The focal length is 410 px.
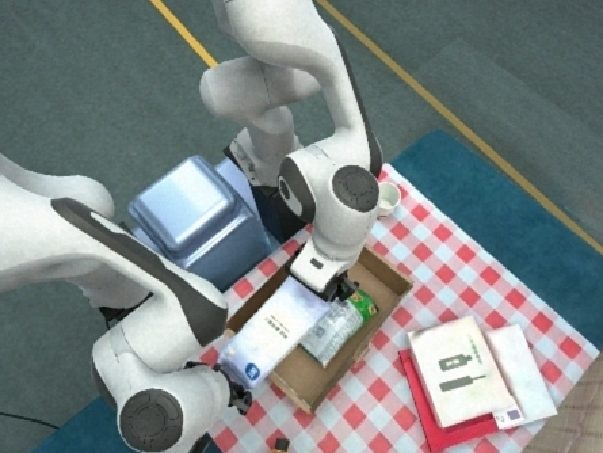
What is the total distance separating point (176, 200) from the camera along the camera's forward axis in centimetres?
110.7

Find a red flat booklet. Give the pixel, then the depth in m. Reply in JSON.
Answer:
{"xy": [450, 437], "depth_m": 0.872}

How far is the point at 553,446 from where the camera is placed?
1074mm

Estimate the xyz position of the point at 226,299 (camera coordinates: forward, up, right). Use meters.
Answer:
(1.029, -0.182, -0.183)

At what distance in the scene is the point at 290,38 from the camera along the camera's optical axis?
0.527 meters

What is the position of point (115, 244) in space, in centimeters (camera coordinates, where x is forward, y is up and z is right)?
(47.1, -2.1, -20.7)

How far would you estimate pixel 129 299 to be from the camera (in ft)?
3.286

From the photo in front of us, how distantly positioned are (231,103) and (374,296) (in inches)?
22.09

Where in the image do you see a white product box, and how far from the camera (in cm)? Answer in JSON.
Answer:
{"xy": [461, 387], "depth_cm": 88.5}

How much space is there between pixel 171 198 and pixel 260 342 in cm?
53.6

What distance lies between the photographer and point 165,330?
51.0 cm

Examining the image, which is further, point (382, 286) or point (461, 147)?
point (461, 147)

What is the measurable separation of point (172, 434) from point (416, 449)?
2.088ft

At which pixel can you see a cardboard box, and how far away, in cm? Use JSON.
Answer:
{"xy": [296, 366], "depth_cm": 95.6}

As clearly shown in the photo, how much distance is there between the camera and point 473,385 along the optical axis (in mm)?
884

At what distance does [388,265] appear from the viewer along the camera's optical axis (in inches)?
36.86

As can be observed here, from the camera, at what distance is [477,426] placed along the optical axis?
0.877 m

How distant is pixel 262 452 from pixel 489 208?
2.751ft

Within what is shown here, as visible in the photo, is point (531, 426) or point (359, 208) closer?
point (359, 208)

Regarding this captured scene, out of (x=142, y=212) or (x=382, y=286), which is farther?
(x=142, y=212)
